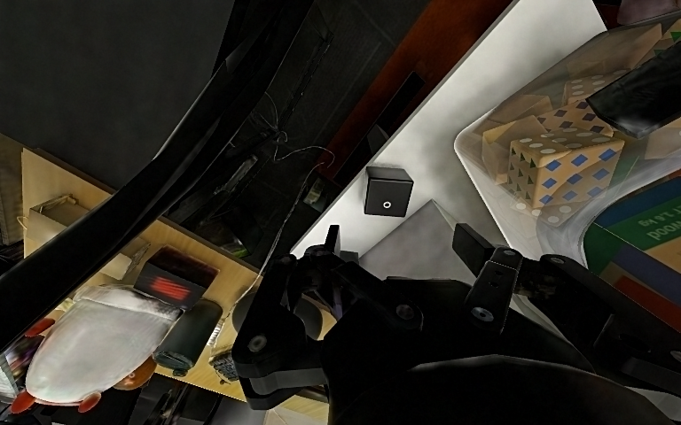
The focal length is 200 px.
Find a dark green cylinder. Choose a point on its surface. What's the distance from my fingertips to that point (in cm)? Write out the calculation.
Where the fingertips would meet: at (393, 228), depth ≈ 17.0 cm
Dark green cylinder: at (179, 350), depth ≈ 41.6 cm
Ahead = object depth − fingertip depth = 41.6 − 17.0 = 24.6 cm
Right of the fingertips ≈ -37.1 cm
Down from the fingertips ≈ 26.8 cm
Total distance = √(ahead² + right² + down²) = √(24.6² + (-37.1)² + 26.8²) = 52.0 cm
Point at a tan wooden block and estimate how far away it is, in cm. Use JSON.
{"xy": [497, 131], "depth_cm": 26.7}
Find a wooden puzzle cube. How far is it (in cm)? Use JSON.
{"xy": [549, 148], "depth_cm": 18.8}
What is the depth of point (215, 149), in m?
0.054
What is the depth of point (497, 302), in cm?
7.3
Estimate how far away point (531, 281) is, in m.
0.103
